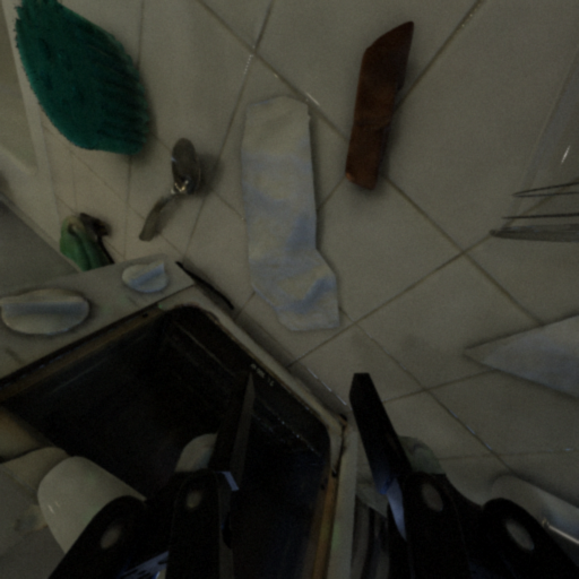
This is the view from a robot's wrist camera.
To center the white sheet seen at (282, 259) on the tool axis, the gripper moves 1.5 cm to the left and 2.8 cm up.
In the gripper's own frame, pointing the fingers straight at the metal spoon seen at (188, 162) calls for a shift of 11.3 cm to the left and 11.9 cm up.
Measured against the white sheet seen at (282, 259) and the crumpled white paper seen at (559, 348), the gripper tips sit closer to the white sheet.
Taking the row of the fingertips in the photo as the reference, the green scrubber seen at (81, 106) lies above it.
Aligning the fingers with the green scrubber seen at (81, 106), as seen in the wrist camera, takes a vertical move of 16.2 cm up.
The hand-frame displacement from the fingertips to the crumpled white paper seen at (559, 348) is 19.6 cm to the right, 1.4 cm down and 3.4 cm forward.
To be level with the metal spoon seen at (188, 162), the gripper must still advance 16.6 cm.
